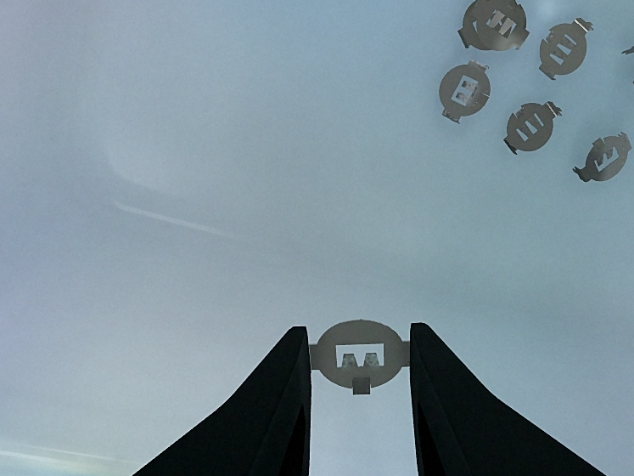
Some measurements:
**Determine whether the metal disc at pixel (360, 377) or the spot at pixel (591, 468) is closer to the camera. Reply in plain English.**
For the metal disc at pixel (360, 377) versus the spot at pixel (591, 468), closer to the camera is the spot at pixel (591, 468).

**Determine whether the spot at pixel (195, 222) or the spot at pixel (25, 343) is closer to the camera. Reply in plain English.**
For the spot at pixel (195, 222) versus the spot at pixel (25, 343), closer to the camera is the spot at pixel (25, 343).

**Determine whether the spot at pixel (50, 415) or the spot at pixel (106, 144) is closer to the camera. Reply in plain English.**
For the spot at pixel (50, 415) versus the spot at pixel (106, 144), closer to the camera is the spot at pixel (50, 415).

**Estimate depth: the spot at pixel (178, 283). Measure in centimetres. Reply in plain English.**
From the viewpoint of this photo, the spot at pixel (178, 283) is 20 cm away.

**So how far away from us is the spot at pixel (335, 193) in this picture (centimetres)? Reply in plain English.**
The scene depth at the spot at pixel (335, 193) is 22 cm.

